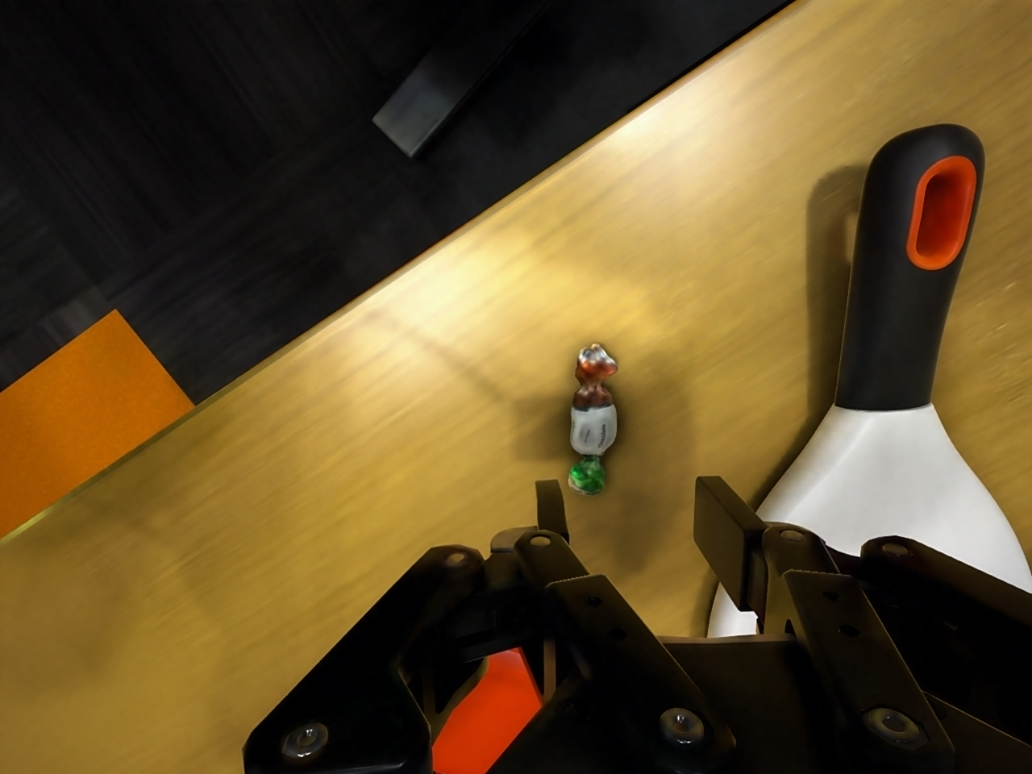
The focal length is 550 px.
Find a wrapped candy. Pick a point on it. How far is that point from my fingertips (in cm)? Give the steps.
Where the fingertips would meet: pixel (625, 506), depth ≈ 16.9 cm
Wrapped candy: pixel (588, 435), depth ≈ 22.8 cm
Forward = object depth - fingertip depth = 22.8 - 16.9 = 5.9 cm
Right of the fingertips ≈ -0.3 cm
Down from the fingertips ≈ -1.7 cm
Distance = sqrt(forward^2 + right^2 + down^2) = sqrt(5.9^2 + (-0.3)^2 + (-1.7)^2) = 6.1 cm
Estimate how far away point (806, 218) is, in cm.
22.5
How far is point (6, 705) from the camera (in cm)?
27.4
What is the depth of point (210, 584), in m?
0.260
